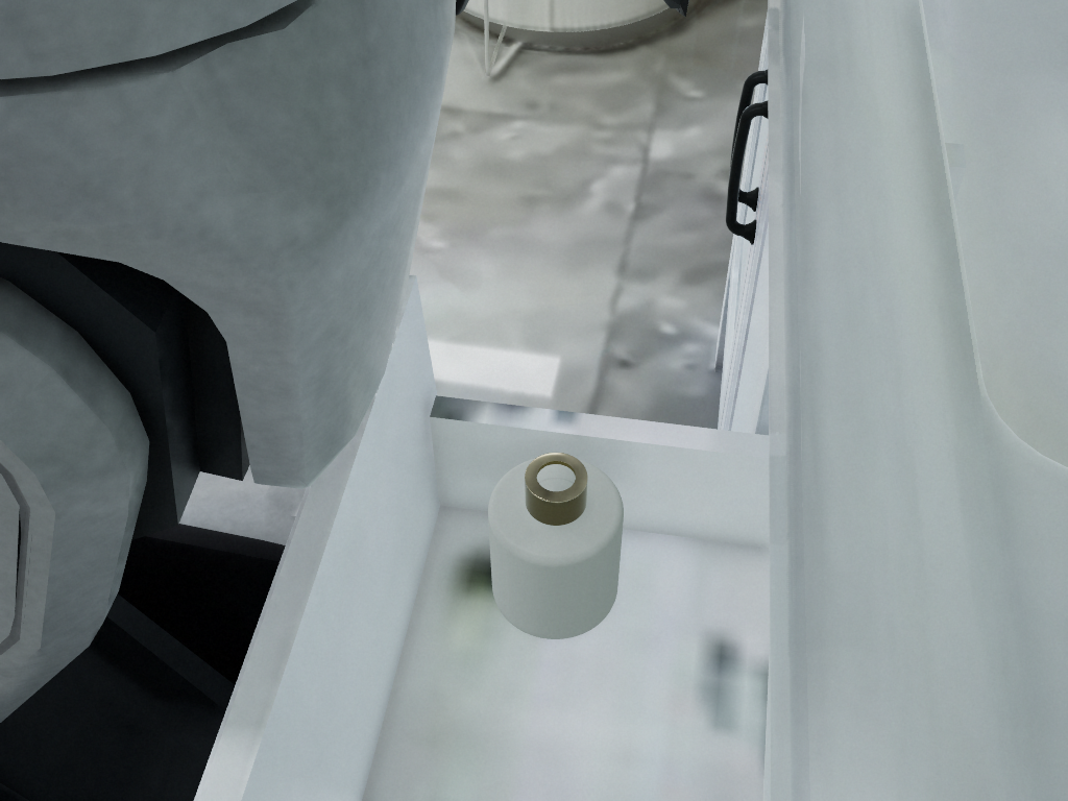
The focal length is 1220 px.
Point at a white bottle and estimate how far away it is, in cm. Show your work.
Pixel: (559, 589)
Endpoints: (490, 549), (620, 549)
Apparent size = 620 − 490 = 130 px
Actual size ≈ 6.3 cm
Distance from the camera = focal length × actual size ÷ apparent size = 1220 × 6.3 ÷ 130 = 59.1 cm
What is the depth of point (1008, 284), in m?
0.597
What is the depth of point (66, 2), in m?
0.244
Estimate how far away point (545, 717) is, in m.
0.594
